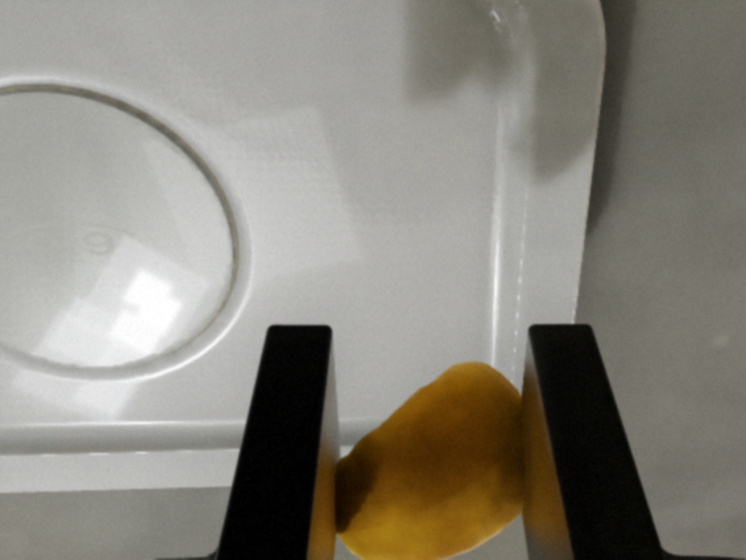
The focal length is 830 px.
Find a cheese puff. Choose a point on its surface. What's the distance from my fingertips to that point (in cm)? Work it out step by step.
Where the fingertips would meet: at (432, 393), depth ≈ 9.3 cm
Cheese puff: at (459, 459), depth ≈ 8.6 cm
Ahead = object depth - fingertip depth = 8.6 - 9.3 = -0.7 cm
Right of the fingertips ≈ 0.3 cm
Down from the fingertips ≈ 0.5 cm
Distance = sqrt(ahead^2 + right^2 + down^2) = sqrt((-0.7)^2 + 0.3^2 + 0.5^2) = 0.9 cm
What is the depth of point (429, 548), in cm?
8.6
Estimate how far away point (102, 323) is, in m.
0.137
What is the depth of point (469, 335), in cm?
14.1
